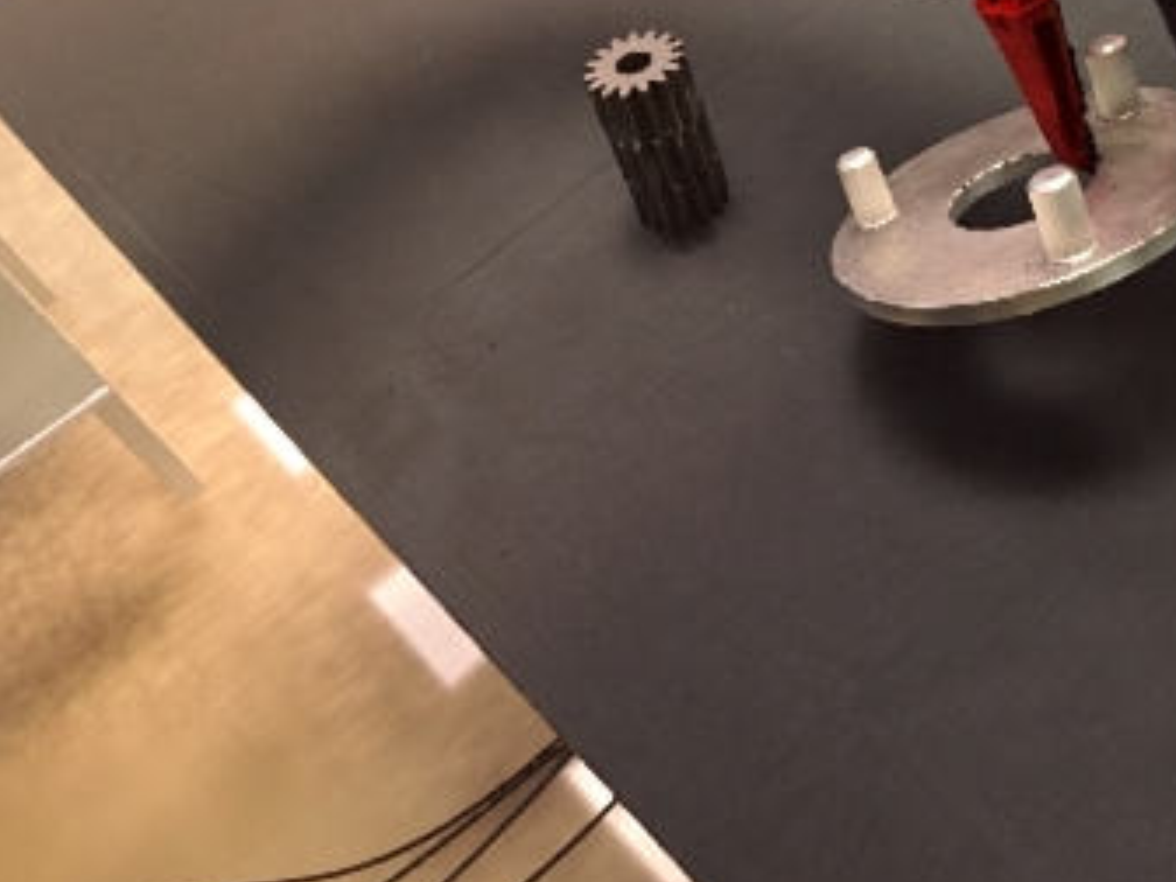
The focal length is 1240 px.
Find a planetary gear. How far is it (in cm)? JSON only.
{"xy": [684, 145], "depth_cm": 51.5}
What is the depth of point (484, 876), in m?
1.34
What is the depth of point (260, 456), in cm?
181.9
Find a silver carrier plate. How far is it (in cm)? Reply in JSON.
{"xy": [1156, 162], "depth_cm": 39.6}
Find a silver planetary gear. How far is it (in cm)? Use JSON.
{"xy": [656, 215], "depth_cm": 53.9}
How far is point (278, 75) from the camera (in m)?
0.71
